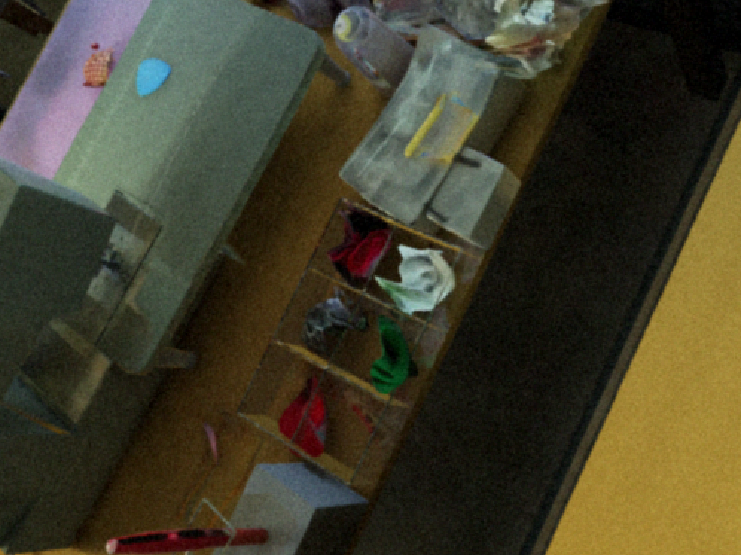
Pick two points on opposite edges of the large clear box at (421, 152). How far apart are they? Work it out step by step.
Actual size ≈ 18.0 cm
Edge pixels: (387, 214), (479, 49)
Size in pixels = sqrt((479 - 387)^2 + (214 - 49)^2) = 189 px
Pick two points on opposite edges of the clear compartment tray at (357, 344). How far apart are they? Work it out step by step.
Actual size ≈ 15.1 cm
Edge pixels: (286, 310), (425, 377)
Size in pixels = sqrt((425 - 286)^2 + (377 - 310)^2) = 154 px
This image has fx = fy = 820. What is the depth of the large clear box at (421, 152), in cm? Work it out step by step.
Depth = focal length * actual size / size in pixels = 820 * 18.0 / 189 = 78.1 cm
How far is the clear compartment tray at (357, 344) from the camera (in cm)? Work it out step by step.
Depth = focal length * actual size / size in pixels = 820 * 15.1 / 154 = 80.4 cm
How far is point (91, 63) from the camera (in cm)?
104.7
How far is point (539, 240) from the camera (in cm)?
154.1
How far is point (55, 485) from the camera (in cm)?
83.0
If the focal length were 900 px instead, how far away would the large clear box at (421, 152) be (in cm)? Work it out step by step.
Depth = focal length * actual size / size in pixels = 900 * 18.0 / 189 = 85.7 cm
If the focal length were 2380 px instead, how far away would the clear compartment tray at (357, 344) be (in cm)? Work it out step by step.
Depth = focal length * actual size / size in pixels = 2380 * 15.1 / 154 = 233.4 cm
